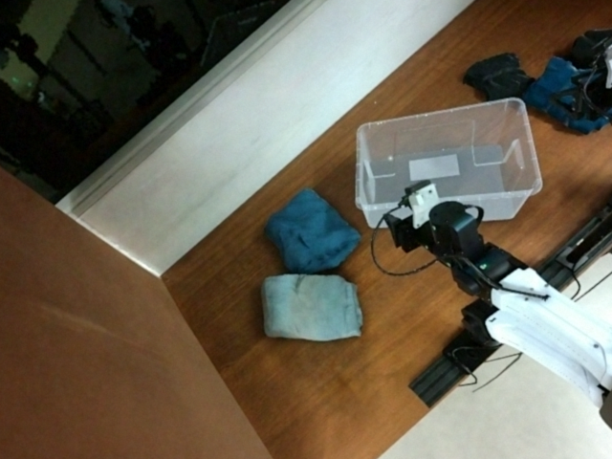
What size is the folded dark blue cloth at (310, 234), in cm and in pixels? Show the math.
Real size ≈ 20.1 cm
Edges: (283, 258), (337, 212)
Size in pixels = sqrt((337 - 283)^2 + (258 - 212)^2) = 71 px
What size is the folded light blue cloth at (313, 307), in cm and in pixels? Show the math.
Real size ≈ 24.8 cm
Edges: (263, 307), (359, 307)
Size in pixels = 359 - 263 = 96 px
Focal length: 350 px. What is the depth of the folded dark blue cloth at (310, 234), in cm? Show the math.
Distance = focal length * real size / size in pixels = 350 * 20.1 / 71 = 99.1 cm
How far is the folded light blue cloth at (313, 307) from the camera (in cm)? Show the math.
Distance = focal length * real size / size in pixels = 350 * 24.8 / 96 = 90.4 cm
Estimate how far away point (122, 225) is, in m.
0.96
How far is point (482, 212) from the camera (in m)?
0.59
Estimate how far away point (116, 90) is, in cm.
78.2
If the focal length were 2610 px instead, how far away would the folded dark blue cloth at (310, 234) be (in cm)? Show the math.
Distance = focal length * real size / size in pixels = 2610 * 20.1 / 71 = 738.9 cm
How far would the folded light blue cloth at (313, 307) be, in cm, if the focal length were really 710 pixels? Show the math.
Distance = focal length * real size / size in pixels = 710 * 24.8 / 96 = 183.4 cm
